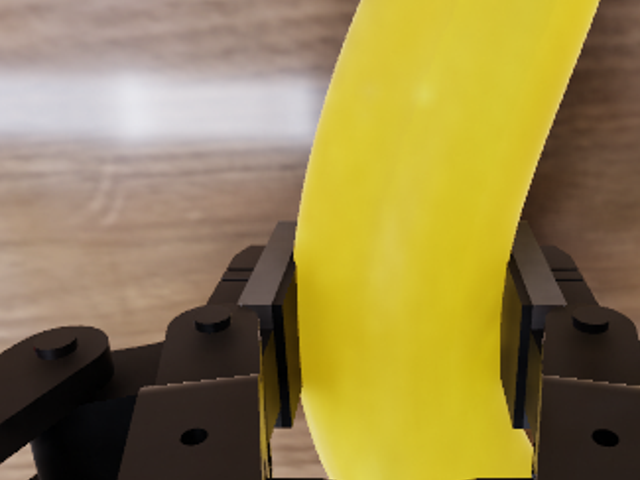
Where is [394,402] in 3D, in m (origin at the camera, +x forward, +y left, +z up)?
(0.108, -0.012, -0.026)

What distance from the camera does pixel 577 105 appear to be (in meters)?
0.129

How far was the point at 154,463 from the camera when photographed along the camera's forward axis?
0.062 meters

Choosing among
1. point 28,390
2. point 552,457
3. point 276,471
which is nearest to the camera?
point 552,457

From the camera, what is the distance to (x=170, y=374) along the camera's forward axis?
0.084 meters

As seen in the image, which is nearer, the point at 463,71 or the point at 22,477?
the point at 463,71

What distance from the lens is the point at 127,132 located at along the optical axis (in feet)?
0.463

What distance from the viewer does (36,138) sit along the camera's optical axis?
0.144 metres

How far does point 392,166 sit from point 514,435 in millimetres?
58

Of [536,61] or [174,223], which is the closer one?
[536,61]

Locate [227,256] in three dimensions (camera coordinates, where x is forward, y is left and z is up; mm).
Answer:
(151, 19, -4)

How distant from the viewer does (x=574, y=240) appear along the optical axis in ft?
0.462

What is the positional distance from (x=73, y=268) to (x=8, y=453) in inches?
3.15

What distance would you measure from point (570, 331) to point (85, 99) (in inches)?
3.98

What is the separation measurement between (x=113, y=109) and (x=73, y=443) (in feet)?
0.234

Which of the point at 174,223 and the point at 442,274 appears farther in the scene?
the point at 174,223

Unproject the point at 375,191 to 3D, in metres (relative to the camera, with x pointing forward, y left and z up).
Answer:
(0.098, -0.008, 0.007)

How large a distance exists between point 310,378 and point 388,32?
0.057m

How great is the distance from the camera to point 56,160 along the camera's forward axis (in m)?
0.145

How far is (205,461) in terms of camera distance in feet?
0.204

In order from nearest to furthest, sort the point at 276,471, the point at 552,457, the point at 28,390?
the point at 552,457, the point at 28,390, the point at 276,471

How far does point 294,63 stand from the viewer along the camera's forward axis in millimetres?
132
